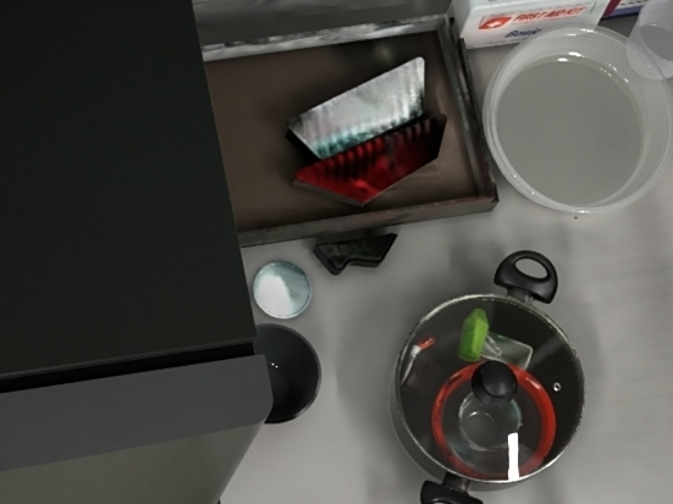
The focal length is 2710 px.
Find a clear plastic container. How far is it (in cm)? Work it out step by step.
Position in the image: (550, 115)
Edge pixels: (579, 23), (579, 213)
Size in the image = 213 - 23 = 190 px
Real size ≈ 26.0 cm
Depth = focal length * real size / size in the image = 2710 * 26.0 / 190 = 370.8 cm
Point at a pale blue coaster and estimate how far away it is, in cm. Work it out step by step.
Position in the image: (290, 293)
Edge pixels: (253, 289), (311, 289)
Size in the image = 311 - 253 = 58 px
Real size ≈ 7.7 cm
Depth = focal length * real size / size in the image = 2710 * 7.7 / 58 = 359.8 cm
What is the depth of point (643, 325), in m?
3.609
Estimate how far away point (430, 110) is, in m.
3.577
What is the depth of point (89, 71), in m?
2.672
